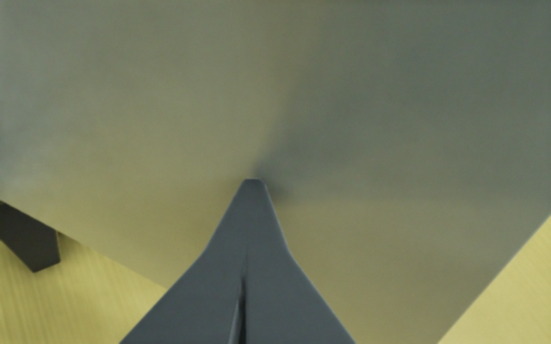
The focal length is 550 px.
Question: Tell me if point column 300, row 248 is beyond 20 centimetres from the camera.
Answer: No.

Question: Tell me if point column 471, row 262 is beyond 6 centimetres from the camera.
Answer: Yes.

Question: Tell me if point column 207, row 238 is beyond 7.8 centimetres from the camera.
Answer: Yes.

Question: Tell me if point column 72, row 2 is beyond 15 centimetres from the camera.
Answer: No.

Question: Tell me if point column 126, row 240 is beyond 9.7 centimetres from the camera.
Answer: Yes.

